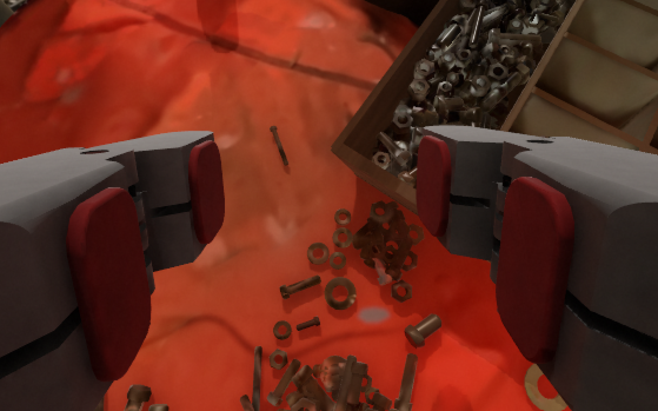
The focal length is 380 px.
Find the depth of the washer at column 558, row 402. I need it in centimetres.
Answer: 19.6
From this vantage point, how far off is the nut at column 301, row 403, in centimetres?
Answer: 18.6
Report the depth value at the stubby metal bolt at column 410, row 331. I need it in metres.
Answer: 0.200
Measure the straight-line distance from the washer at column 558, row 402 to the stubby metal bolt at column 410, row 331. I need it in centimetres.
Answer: 8.2
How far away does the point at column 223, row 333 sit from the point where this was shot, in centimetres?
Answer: 21.2
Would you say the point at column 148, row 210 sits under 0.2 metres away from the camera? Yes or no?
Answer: Yes.
